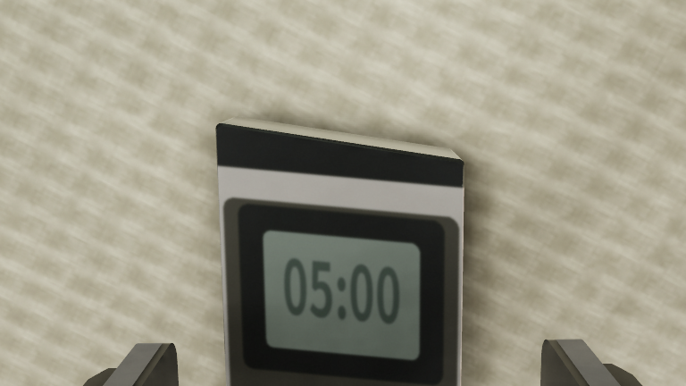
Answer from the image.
Input: Within 3.9 centimeters, is the end effector aimed at point (438, 350)? Reply YES or NO.
Output: YES
Input: Within 3 centimeters, is the end effector aimed at point (440, 322)? Reply YES or NO.
Output: YES
Input: Within 1 centimeter, is the end effector aimed at point (270, 257)? Reply YES or NO.
Output: NO
Input: Could you estimate how far point (438, 350) is from the camera?
Output: 17.0 centimeters
Input: How much more forward travel do the fingers need to be level with point (440, 322)?
Output: 2.0 centimeters
